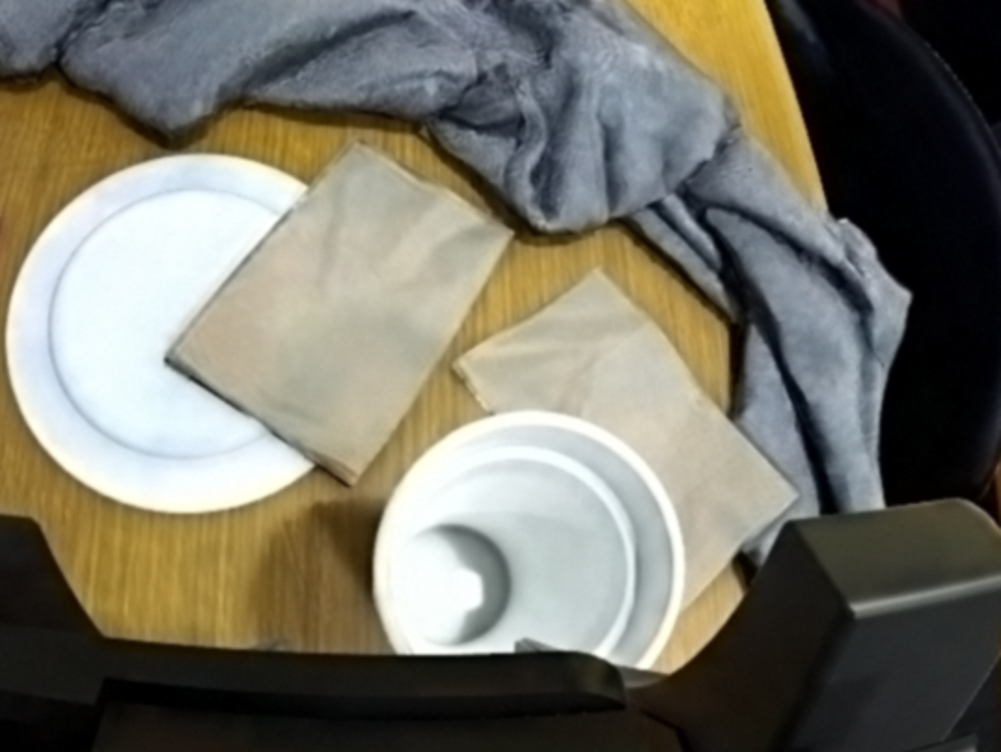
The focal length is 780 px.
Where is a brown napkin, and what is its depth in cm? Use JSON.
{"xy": [396, 299], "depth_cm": 38.4}
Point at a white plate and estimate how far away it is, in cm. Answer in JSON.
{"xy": [211, 208], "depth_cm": 38.6}
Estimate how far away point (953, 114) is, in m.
0.494
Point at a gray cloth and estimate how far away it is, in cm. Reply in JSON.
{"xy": [325, 30], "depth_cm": 39.5}
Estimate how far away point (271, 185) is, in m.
0.405
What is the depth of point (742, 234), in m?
0.394
